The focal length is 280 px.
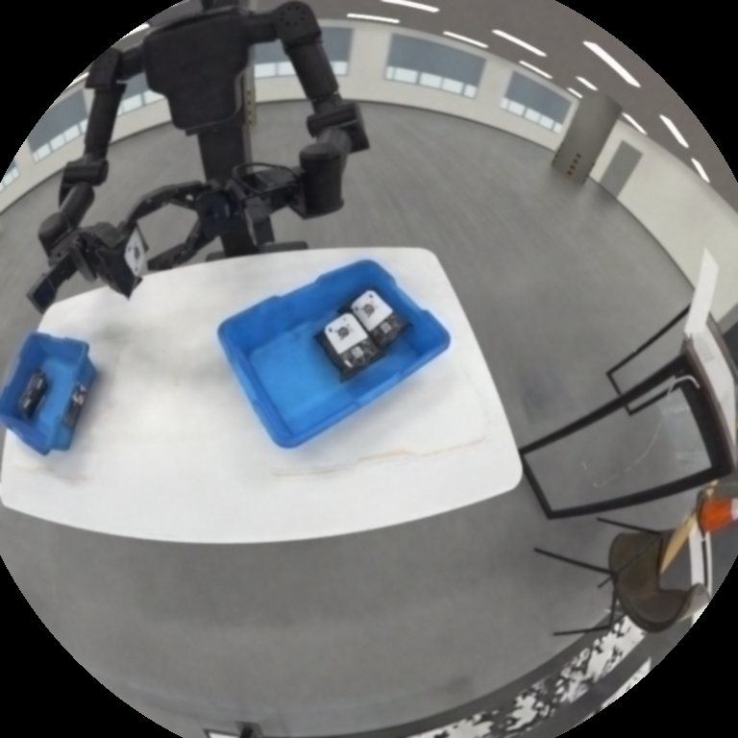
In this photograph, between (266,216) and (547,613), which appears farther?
(547,613)

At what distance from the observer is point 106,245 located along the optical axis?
0.760 feet

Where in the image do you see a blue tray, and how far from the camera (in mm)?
[57, 425], 274 mm

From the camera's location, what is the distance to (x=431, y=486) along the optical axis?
0.41 metres

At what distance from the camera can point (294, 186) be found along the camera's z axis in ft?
1.17

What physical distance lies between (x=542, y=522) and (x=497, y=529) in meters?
0.27

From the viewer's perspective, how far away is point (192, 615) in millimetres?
690

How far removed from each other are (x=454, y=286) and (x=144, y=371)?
172.7cm

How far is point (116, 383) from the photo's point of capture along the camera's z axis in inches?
15.99

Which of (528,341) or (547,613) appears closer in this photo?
(547,613)

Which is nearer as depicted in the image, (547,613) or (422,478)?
(422,478)

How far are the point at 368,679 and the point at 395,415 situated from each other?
3.924ft

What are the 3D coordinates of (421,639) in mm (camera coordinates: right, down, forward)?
(213, 1099, 772)

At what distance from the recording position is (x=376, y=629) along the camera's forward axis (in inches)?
31.01

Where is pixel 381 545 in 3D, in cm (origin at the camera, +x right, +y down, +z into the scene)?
(4.7, 69.6, 97.7)

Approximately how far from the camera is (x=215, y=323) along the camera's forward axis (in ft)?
1.65

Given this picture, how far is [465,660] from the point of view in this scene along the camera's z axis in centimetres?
71.1

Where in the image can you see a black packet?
[344,355]

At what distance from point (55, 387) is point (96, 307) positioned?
233mm
